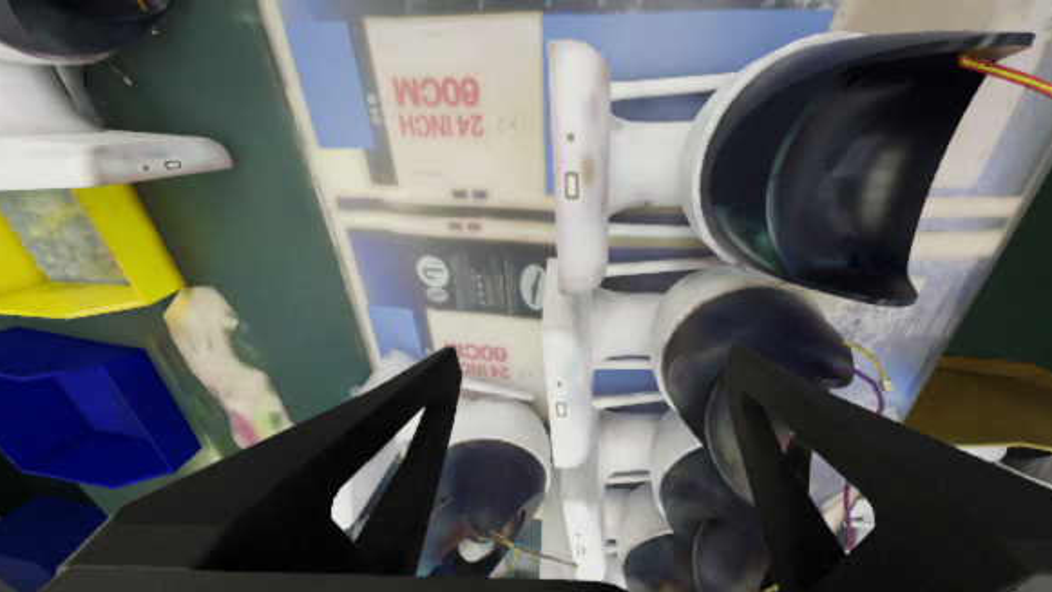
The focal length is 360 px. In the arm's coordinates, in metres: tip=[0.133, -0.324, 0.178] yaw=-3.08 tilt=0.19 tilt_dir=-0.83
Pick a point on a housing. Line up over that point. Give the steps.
Housing: at (824, 181)
Spot straight below the gripper: (616, 234)
Gap right in the image ≈ 0.101 m
Gap up in the image ≈ 0.045 m
Image right, in the arm's axes = (cos(yaw), sin(yaw)) = (cos(-3.08), sin(-3.08)) = (-0.998, -0.062)
Image up, in the arm's axes = (-sin(yaw), cos(yaw)) = (0.062, -0.998)
Move = gap right · image right + gap up · image up = 0.101 · (-0.998, -0.062) + 0.045 · (0.062, -0.998) = (-0.098, -0.051) m
Target = tip + move = (0.133, -0.324) + (-0.098, -0.051) = (0.035, -0.375) m
Length of the move = √((-0.098)² + (-0.051)²) = 0.110 m
Already lined up (within 0.02 m)? 0.110 ≥ 0.02, so no
